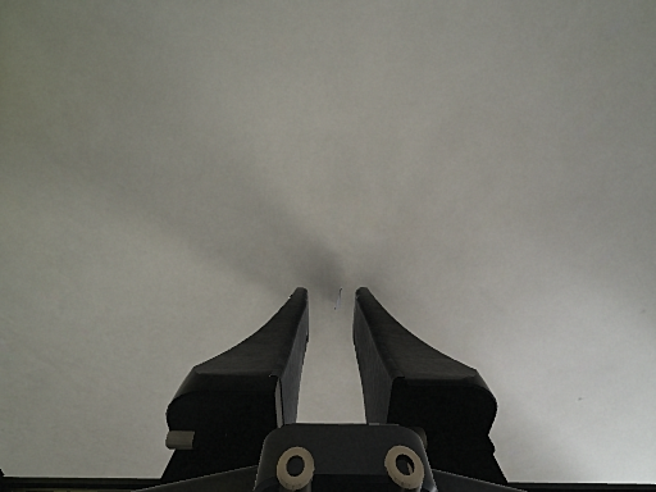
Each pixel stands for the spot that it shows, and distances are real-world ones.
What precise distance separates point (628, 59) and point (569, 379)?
6.73 inches

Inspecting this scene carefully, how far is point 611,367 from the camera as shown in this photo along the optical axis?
0.16 metres

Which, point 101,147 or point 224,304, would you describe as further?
point 224,304

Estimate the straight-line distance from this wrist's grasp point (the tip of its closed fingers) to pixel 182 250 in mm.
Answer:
79

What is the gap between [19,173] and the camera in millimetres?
116

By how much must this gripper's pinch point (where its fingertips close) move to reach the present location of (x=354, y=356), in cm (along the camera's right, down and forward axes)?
(1.4, 3.7, 2.6)

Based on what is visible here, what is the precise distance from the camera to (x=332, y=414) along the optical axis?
172 millimetres

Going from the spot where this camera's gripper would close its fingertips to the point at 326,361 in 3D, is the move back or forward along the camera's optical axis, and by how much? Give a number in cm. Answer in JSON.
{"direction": "forward", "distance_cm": 2.8}

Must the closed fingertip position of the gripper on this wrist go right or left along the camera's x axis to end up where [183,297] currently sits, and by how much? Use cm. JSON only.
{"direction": "left", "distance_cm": 7.9}

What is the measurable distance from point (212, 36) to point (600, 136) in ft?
0.54

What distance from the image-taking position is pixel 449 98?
106mm

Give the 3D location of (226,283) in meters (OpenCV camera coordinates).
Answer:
(-0.053, 0.020, 0.136)

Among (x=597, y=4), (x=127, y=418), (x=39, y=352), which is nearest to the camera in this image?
(x=597, y=4)

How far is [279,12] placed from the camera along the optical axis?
0.10m

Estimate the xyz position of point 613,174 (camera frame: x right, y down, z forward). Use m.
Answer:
(0.129, -0.032, 0.118)

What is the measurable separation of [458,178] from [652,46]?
8.3 centimetres

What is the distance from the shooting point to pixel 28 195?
11.9 cm

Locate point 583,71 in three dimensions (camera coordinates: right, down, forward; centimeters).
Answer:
(10.1, -6.9, 10.3)

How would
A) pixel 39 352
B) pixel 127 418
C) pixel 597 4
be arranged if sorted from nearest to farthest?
1. pixel 597 4
2. pixel 39 352
3. pixel 127 418

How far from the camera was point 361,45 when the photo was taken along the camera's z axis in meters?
0.10

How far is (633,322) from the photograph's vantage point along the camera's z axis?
0.15 m

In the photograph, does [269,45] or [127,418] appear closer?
[269,45]

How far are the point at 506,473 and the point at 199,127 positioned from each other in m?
0.30

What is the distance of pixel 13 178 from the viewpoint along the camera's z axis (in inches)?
4.59

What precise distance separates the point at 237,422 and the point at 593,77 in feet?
0.56

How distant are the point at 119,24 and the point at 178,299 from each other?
0.12 meters

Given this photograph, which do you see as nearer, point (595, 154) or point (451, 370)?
point (451, 370)
